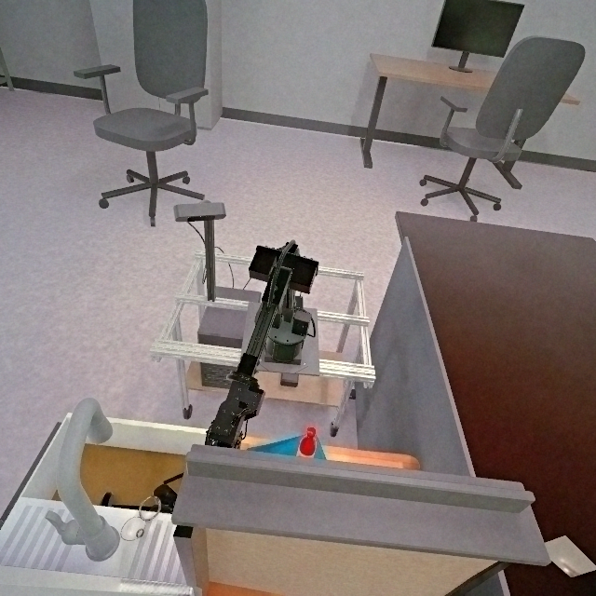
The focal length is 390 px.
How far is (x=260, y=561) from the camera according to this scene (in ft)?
1.687

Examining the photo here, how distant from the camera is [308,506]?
1.204 ft

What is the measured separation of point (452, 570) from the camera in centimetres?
44.4

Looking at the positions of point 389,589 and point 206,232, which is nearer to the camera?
point 389,589

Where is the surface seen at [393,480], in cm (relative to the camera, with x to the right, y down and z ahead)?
(8.8, 16.8, 36.2)

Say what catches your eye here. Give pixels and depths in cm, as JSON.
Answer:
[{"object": "tap lever", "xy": [70, 539], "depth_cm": 58.4}, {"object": "red bottle", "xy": [306, 443], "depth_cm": 70.4}, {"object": "tap spout", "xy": [81, 426], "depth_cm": 51.9}]

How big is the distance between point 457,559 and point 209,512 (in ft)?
0.900

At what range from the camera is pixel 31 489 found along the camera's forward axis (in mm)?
692

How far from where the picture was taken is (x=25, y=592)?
0.532m

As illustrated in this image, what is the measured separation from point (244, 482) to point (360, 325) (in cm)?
76.0

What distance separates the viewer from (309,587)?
56.0 centimetres

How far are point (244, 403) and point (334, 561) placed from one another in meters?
0.220

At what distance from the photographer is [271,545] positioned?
470mm

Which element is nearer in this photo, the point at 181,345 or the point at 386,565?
the point at 386,565

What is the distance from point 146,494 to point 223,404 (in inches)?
15.79

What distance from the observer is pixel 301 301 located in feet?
3.322

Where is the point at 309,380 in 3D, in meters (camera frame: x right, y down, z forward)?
(0.041, 0.288, 1.367)

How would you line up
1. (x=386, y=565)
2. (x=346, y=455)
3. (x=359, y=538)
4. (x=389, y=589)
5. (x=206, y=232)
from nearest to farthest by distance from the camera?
(x=359, y=538)
(x=386, y=565)
(x=389, y=589)
(x=346, y=455)
(x=206, y=232)
